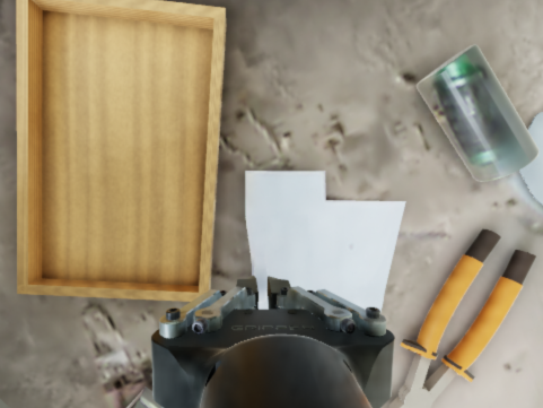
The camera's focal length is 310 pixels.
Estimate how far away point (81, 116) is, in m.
0.249
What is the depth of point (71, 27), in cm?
24.1
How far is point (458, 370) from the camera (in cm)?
27.7
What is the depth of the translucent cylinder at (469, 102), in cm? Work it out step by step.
True size ≈ 10.3 cm
Edge pixels: (444, 62), (513, 172)
Size in the image = √((513 − 444)² + (172 − 62)²) = 130 px
Depth = focal length × true size / size in the image = 310 × 10.3 / 130 = 24.6 cm
